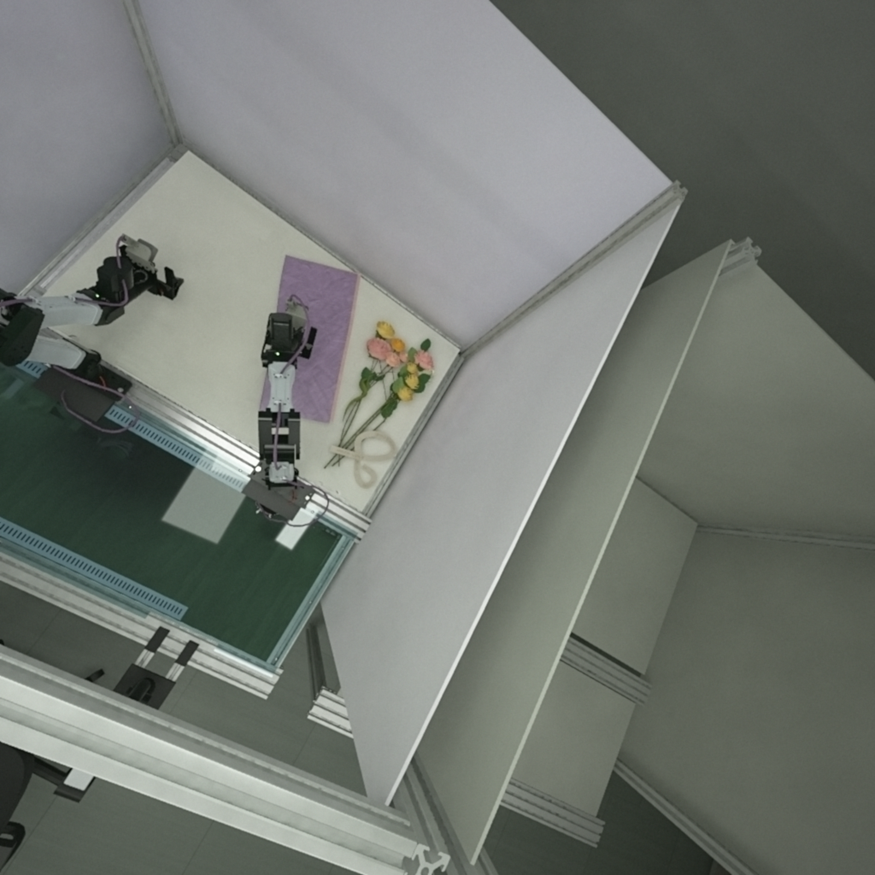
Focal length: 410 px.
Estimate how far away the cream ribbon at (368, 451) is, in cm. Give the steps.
Actual span ≈ 15.6 cm
Edges: (353, 464), (388, 436)
Span in pixels = √((388 − 353)² + (464 − 436)²) = 45 px
Distance = focal length × actual span ÷ span in pixels = 410 × 15.6 ÷ 45 = 142.1 cm
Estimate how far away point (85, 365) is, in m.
1.08
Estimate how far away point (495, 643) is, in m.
0.69
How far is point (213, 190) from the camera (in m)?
1.36
